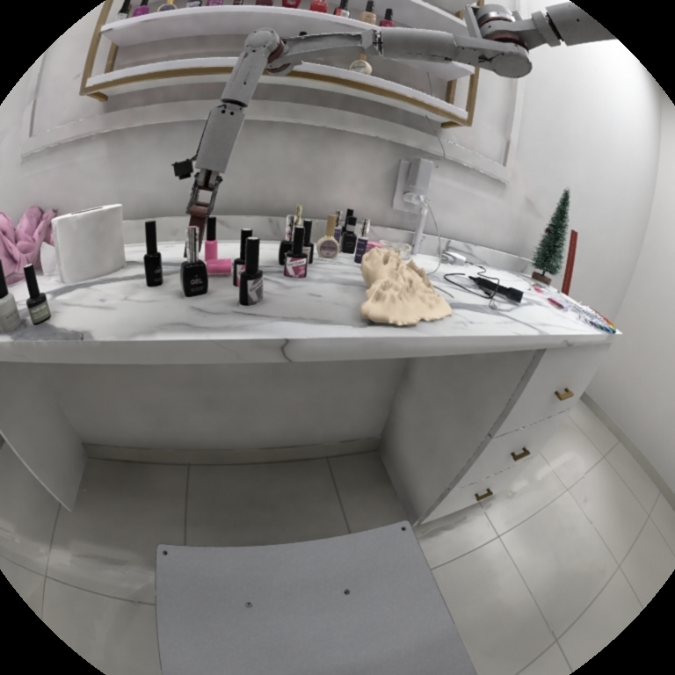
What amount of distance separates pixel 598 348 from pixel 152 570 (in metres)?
1.488

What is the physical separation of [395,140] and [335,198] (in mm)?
207

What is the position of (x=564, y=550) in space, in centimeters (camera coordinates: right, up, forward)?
(98.5, -92.4, 68.2)

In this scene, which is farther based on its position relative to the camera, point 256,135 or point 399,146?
point 399,146

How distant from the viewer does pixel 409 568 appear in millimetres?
436

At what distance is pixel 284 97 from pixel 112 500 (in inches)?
53.92

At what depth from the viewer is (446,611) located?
0.343 meters

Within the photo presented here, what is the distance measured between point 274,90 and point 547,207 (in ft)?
3.130

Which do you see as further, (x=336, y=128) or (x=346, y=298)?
(x=336, y=128)

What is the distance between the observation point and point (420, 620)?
0.329m

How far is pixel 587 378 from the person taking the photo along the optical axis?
0.609 metres

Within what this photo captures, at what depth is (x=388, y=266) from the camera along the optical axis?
1.218 ft

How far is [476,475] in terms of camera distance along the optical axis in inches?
26.73

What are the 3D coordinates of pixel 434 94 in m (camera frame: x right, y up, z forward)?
(0.246, 0.616, 0.498)

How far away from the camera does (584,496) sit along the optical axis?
914 mm

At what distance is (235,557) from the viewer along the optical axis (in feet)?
1.350
